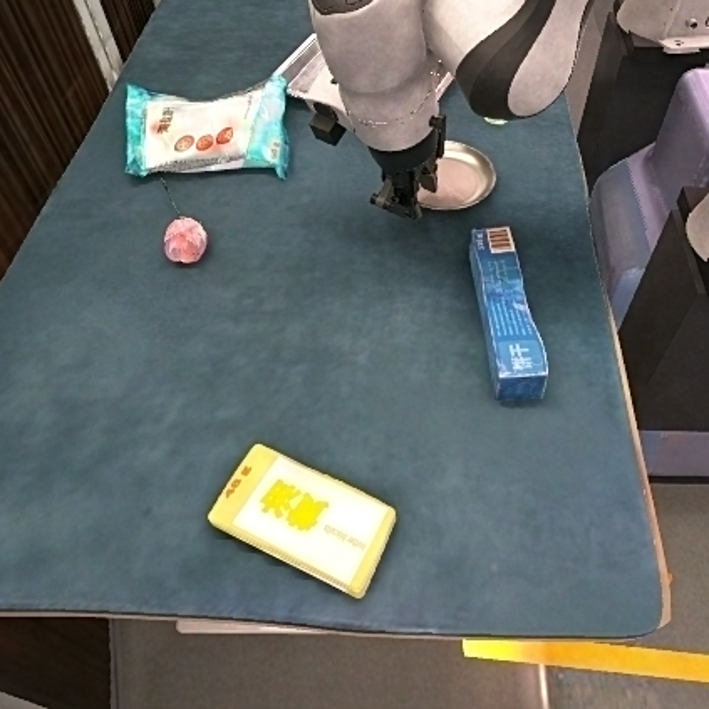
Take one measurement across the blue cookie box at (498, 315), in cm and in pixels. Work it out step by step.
True size ~ 5.1 cm
Edge pixels: (481, 318), (529, 310)
Size in the image = sqrt((529 - 481)**2 + (318 - 310)**2) = 49 px
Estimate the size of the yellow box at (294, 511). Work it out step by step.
True size ~ 15.0 cm
Edge pixels: (229, 479), (380, 555)
Size in the image = sqrt((380 - 229)**2 + (555 - 479)**2) = 169 px
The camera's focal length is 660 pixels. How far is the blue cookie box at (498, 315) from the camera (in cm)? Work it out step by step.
Depth = focal length * true size / size in the image = 660 * 5.1 / 49 = 68.7 cm
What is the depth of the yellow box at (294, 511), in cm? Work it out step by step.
Depth = focal length * true size / size in the image = 660 * 15.0 / 169 = 58.6 cm
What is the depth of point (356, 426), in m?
0.64
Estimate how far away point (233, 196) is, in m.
0.83
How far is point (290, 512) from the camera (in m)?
0.56
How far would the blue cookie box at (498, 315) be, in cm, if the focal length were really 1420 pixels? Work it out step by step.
Depth = focal length * true size / size in the image = 1420 * 5.1 / 49 = 147.8 cm
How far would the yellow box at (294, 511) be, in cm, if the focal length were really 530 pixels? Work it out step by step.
Depth = focal length * true size / size in the image = 530 * 15.0 / 169 = 47.0 cm
